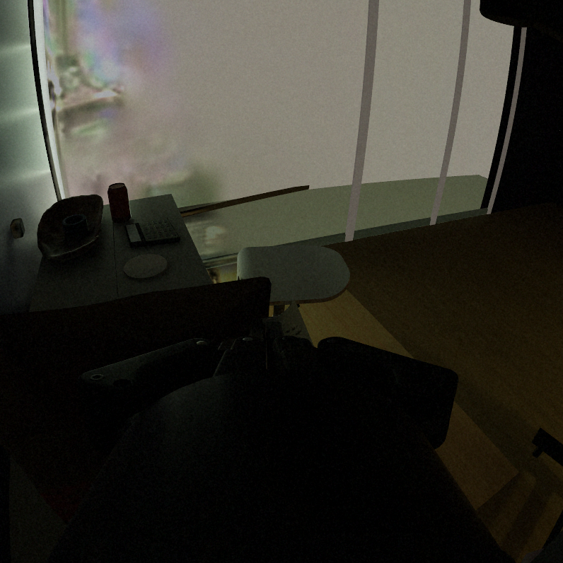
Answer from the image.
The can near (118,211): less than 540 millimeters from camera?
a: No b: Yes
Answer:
a: No
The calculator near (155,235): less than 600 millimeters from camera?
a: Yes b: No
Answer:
b: No
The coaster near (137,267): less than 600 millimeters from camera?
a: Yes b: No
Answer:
b: No
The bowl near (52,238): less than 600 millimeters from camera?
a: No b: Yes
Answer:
a: No
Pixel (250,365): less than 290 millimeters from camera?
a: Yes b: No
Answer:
a: Yes
